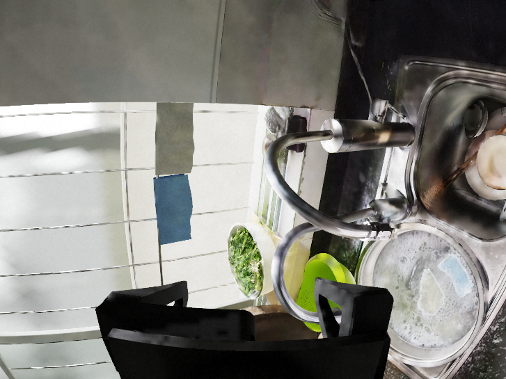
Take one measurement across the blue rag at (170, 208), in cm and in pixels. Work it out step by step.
Actual span ~ 8.6 cm
Edges: (155, 211), (192, 206)
Apparent span = sqrt((192 - 155)**2 + (211 - 206)**2) = 37 px
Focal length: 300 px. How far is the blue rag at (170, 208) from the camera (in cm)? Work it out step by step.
Distance = focal length * actual span / apparent span = 300 * 8.6 / 37 = 69.7 cm
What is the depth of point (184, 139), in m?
0.625
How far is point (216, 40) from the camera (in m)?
0.479
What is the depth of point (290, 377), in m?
0.084
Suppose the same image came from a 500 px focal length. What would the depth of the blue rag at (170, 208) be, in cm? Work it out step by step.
Distance = focal length * actual span / apparent span = 500 * 8.6 / 37 = 116.2 cm
